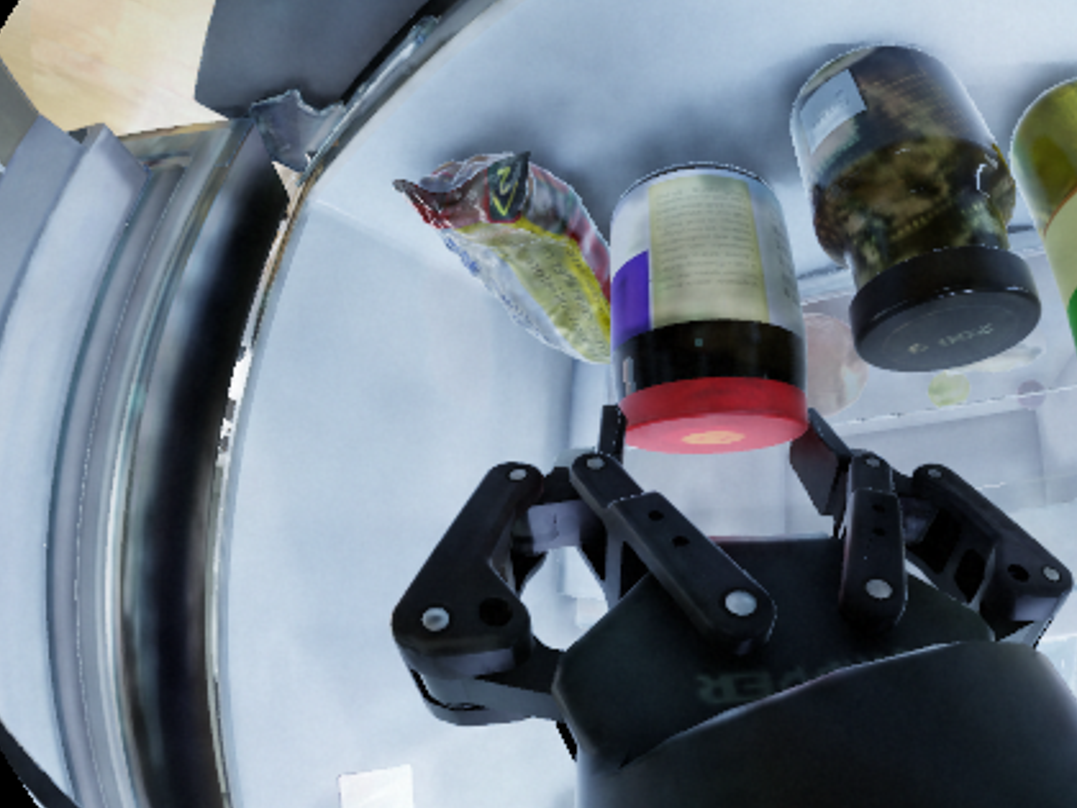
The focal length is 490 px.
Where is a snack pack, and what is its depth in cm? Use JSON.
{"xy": [552, 262], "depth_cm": 19.8}
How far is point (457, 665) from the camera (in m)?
0.07
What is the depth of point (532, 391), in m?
0.29
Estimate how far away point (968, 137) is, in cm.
9.2
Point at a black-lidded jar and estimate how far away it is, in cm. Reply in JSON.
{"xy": [868, 111], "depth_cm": 10.6}
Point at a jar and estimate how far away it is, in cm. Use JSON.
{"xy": [714, 319], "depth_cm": 13.4}
